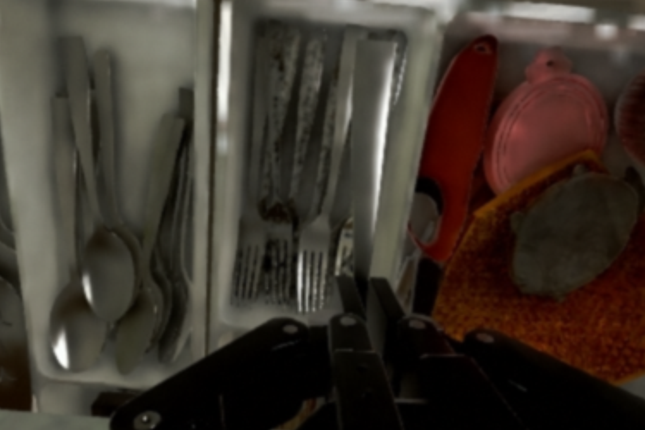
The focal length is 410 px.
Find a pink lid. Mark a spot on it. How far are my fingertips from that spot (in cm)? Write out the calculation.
Where the fingertips would meet: at (358, 299), depth ≈ 17.0 cm
Pink lid: at (534, 116), depth ≈ 26.4 cm
Forward = object depth - fingertip depth = 26.4 - 17.0 = 9.4 cm
Right of the fingertips ≈ 12.9 cm
Down from the fingertips ≈ -10.2 cm
Straight-line distance = √(forward² + right² + down²) = √(9.4² + 12.9² + (-10.2)²) = 18.9 cm
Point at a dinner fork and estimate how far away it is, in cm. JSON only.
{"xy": [315, 236], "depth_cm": 30.1}
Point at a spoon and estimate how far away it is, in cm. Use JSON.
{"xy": [135, 319], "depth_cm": 31.9}
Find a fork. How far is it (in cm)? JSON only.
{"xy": [363, 171], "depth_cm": 16.3}
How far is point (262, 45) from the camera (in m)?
0.27
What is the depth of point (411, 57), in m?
0.26
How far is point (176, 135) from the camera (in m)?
0.28
